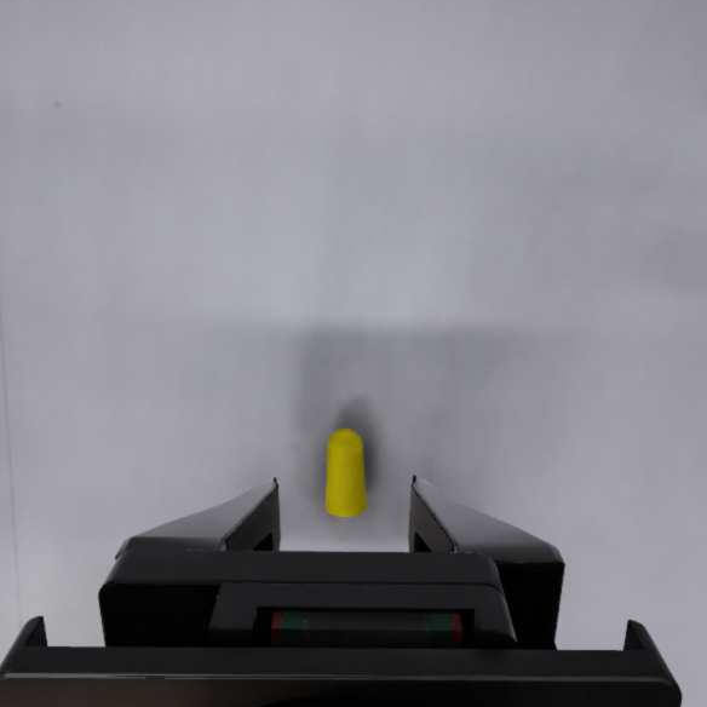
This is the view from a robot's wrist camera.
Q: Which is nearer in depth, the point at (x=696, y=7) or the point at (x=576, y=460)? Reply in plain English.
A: Of the point at (x=696, y=7) and the point at (x=576, y=460), the camera is closer to the point at (x=696, y=7).
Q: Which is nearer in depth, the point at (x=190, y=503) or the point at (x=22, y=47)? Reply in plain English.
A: Of the point at (x=190, y=503) and the point at (x=22, y=47), the camera is closer to the point at (x=22, y=47).
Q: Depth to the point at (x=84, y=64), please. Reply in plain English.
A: The distance from the camera to the point at (x=84, y=64) is 19 centimetres.
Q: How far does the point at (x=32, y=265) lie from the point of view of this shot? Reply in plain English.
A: The point at (x=32, y=265) sits 21 centimetres from the camera.
